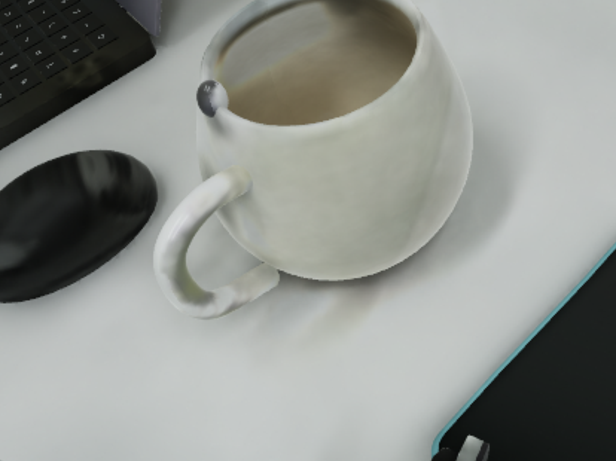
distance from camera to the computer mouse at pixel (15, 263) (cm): 33.9
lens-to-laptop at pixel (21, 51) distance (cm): 45.4
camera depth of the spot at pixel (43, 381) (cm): 33.0
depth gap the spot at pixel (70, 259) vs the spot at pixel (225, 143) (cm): 7.8
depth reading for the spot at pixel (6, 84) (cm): 43.6
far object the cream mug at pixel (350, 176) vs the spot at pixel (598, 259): spot at pixel (598, 259)
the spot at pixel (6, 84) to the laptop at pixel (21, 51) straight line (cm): 3.0
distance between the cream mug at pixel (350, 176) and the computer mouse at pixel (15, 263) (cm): 17.2
